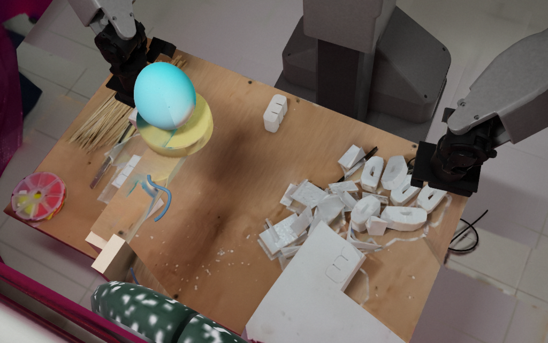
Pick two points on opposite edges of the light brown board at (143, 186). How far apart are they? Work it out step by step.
Real size: about 14.4 cm
Endpoints: (106, 240), (165, 156)
Size in the image = sqrt((165 - 106)^2 + (240 - 156)^2) = 103 px
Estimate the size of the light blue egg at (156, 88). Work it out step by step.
Real size: about 8.7 cm
Endpoints: (140, 72), (188, 120)
Size in the image = sqrt((188 - 140)^2 + (120 - 72)^2) = 68 px
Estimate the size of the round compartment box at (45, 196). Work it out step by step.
Real size: about 11.4 cm
Endpoints: (11, 196), (65, 196)
Size in the image = 65 - 11 = 54 px
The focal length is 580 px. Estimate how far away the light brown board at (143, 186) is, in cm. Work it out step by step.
Depth = focal length * real size / size in the image = 580 * 14.4 / 103 = 81.1 cm
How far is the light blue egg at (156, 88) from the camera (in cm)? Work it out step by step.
Depth = focal length * real size / size in the image = 580 * 8.7 / 68 = 74.2 cm
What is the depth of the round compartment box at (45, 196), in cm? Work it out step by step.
Depth = focal length * real size / size in the image = 580 * 11.4 / 54 = 122.4 cm
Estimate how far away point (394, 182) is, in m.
1.137
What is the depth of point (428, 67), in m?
1.680
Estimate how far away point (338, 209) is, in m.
1.112
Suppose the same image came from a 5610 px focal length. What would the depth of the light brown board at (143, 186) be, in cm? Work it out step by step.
Depth = focal length * real size / size in the image = 5610 * 14.4 / 103 = 784.3 cm
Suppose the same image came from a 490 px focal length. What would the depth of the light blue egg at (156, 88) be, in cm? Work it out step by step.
Depth = focal length * real size / size in the image = 490 * 8.7 / 68 = 62.7 cm
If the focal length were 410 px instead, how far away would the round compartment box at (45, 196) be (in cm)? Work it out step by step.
Depth = focal length * real size / size in the image = 410 * 11.4 / 54 = 86.6 cm
